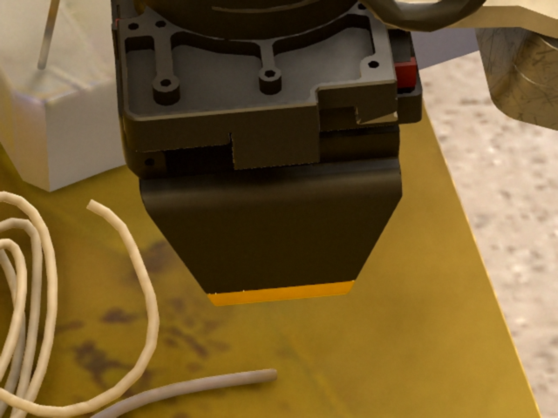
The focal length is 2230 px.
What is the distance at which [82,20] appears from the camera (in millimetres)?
681

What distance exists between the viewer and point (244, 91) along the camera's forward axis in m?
0.486

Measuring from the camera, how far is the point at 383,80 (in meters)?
0.481

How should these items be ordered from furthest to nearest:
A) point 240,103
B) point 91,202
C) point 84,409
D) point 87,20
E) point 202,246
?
point 87,20 > point 91,202 > point 84,409 > point 202,246 > point 240,103

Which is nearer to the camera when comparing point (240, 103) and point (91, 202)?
point (240, 103)

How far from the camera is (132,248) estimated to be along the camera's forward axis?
627mm

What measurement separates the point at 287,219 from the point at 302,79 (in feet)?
0.140

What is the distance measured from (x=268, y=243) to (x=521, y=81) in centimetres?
7.0

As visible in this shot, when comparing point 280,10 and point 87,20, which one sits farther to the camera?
point 87,20

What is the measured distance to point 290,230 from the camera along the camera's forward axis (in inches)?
20.50

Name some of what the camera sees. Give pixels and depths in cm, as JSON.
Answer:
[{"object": "short curved tube", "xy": [259, 376], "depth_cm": 62.2}, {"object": "coiled white wire", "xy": [13, 344], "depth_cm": 61.6}]

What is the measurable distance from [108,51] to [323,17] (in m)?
0.187

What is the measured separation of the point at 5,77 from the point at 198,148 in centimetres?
16.0

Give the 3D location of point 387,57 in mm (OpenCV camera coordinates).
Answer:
(24, -33, 487)

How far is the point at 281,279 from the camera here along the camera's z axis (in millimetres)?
533

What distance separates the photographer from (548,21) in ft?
1.622

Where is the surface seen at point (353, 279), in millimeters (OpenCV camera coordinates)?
(18, 17, 536)

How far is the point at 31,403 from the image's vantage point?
567 millimetres
